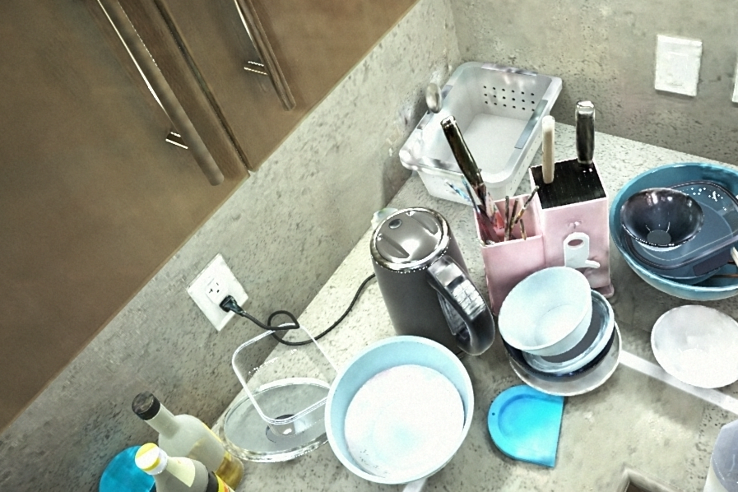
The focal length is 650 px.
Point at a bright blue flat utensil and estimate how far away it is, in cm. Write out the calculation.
Position in the image: (526, 424)
Edges: (488, 418), (559, 429)
Size in the image = sqrt((559 - 488)^2 + (429 - 418)^2) = 72 px
Actual size: about 10.4 cm
Depth = focal length * actual size / size in the image = 650 * 10.4 / 72 = 93.9 cm
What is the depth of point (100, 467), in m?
0.908
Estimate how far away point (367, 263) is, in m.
1.247
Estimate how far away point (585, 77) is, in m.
1.269
